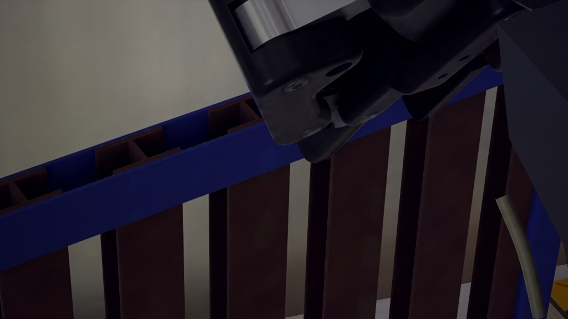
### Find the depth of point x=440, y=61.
34.3 centimeters

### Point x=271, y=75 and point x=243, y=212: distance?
15.1 centimeters

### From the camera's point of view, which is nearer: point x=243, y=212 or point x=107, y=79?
point x=243, y=212

